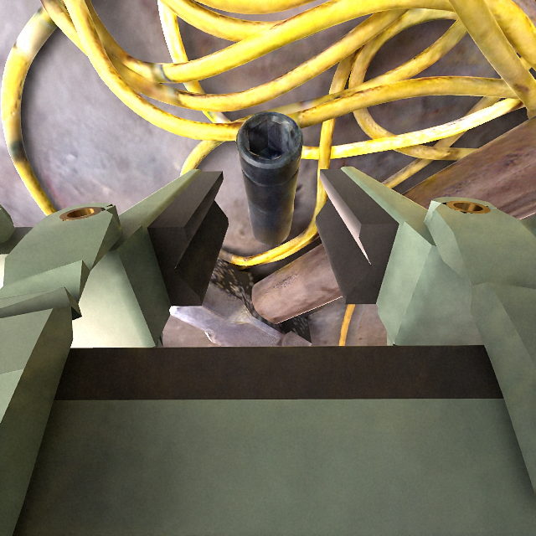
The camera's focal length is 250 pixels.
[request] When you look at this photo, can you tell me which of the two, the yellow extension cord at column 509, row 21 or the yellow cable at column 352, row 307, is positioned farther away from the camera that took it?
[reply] The yellow cable is further away.
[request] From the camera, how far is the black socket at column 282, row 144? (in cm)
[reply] It's roughly 9.2 cm from the lens.
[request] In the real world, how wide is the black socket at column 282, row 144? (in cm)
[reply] Somewhere near 2.1 cm.
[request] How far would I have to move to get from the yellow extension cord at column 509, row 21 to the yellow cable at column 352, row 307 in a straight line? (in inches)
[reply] Approximately 6.9 in.
